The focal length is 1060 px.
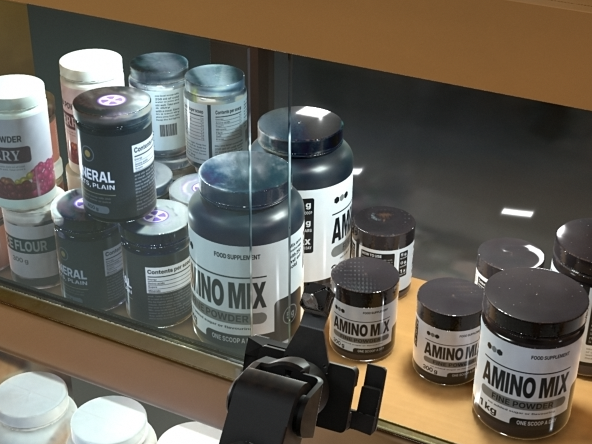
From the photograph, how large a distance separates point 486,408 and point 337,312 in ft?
0.784

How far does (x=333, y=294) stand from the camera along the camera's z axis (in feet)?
3.400

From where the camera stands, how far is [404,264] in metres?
1.548

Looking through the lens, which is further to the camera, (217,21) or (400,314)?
(400,314)

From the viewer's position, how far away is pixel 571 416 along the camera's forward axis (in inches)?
53.08

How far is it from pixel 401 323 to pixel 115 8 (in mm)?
609

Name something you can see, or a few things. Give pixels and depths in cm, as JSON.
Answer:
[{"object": "small black tub", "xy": [450, 357], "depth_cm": 137.3}]

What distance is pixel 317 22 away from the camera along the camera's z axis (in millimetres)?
1112

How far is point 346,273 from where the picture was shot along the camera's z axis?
1.425 meters

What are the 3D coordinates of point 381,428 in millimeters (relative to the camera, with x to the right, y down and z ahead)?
(106, 257, 1322)

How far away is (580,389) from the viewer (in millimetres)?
1395

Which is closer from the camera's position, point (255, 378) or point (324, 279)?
point (255, 378)

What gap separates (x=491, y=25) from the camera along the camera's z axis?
102.4 centimetres

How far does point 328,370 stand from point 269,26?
37.5 centimetres

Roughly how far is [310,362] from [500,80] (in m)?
0.334

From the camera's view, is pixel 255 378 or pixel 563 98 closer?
pixel 255 378

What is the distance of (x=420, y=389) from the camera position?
139.4 centimetres

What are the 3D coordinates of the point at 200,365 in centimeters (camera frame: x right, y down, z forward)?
(-12.8, 19.1, 142.0)
